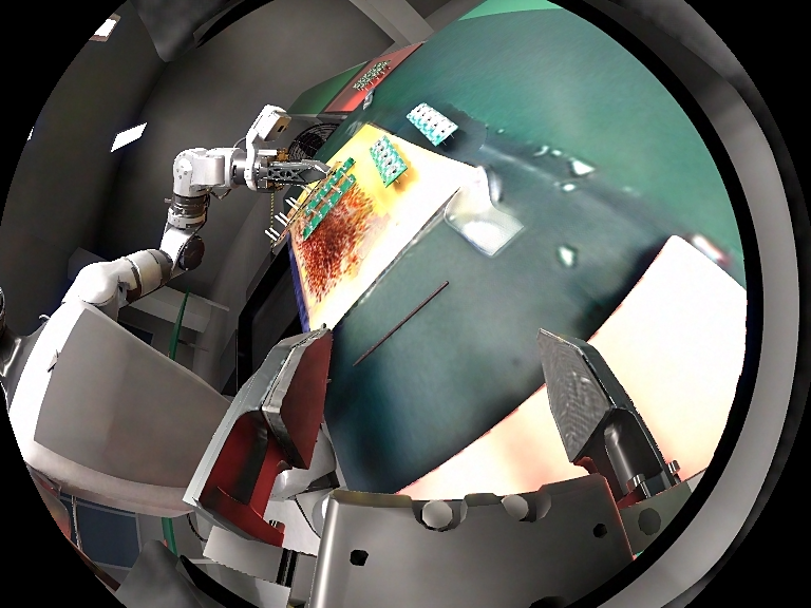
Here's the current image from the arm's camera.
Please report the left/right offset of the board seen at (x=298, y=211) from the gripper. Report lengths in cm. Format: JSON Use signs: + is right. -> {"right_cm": -16.5}
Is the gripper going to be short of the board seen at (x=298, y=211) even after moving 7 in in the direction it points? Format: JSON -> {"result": true}
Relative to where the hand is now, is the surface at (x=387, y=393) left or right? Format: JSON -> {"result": "left"}
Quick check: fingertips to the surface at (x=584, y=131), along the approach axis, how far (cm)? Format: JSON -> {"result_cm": 20.0}
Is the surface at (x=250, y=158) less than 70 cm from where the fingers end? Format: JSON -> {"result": true}
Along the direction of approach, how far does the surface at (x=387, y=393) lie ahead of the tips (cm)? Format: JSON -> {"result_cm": 11.2}
